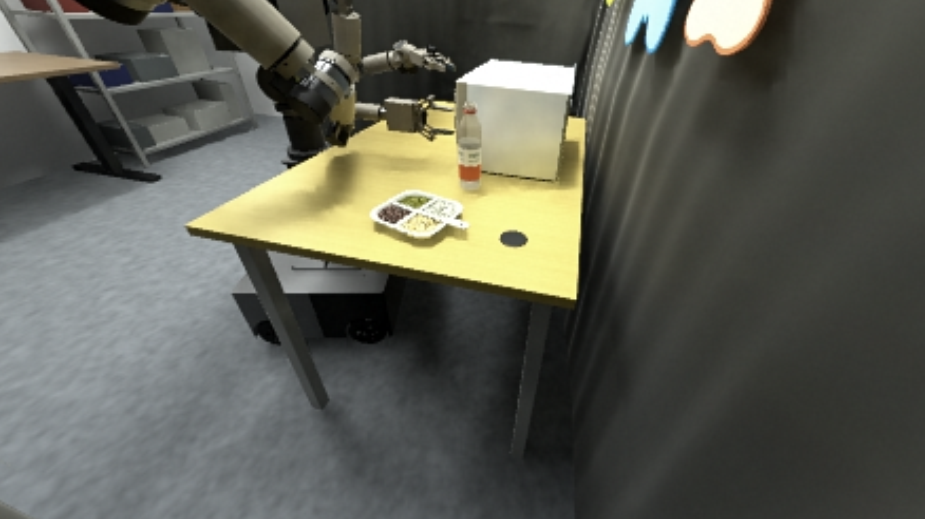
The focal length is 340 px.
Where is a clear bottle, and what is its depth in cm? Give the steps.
Location: (465, 157)
Edge pixels: (469, 103), (469, 189)
Apparent span = 189 - 103 = 86 px
True span ≈ 21.0 cm
Distance = focal length * true span / apparent span = 340 * 21.0 / 86 = 83.0 cm
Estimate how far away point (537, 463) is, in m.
1.046
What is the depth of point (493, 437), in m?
1.099
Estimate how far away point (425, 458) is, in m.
1.036
